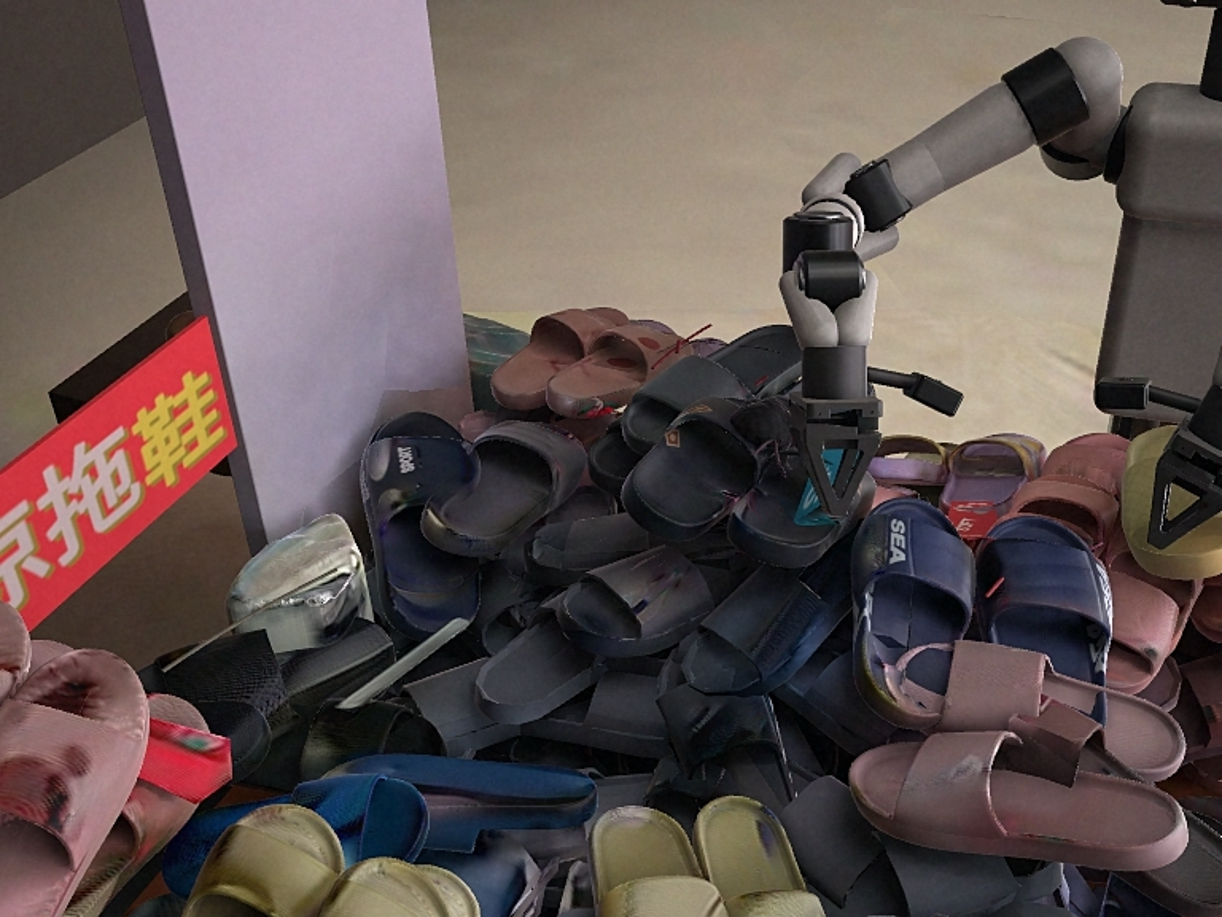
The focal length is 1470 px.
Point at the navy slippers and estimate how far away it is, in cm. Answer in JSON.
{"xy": [1019, 586], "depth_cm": 132.0}
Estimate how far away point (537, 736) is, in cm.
143.1
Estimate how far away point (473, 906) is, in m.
1.156
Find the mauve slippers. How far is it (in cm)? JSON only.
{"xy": [1001, 809], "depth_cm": 118.5}
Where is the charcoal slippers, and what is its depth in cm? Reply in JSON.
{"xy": [793, 530], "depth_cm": 136.4}
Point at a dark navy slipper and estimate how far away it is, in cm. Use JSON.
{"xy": [414, 484], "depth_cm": 155.4}
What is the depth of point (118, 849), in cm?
102.7
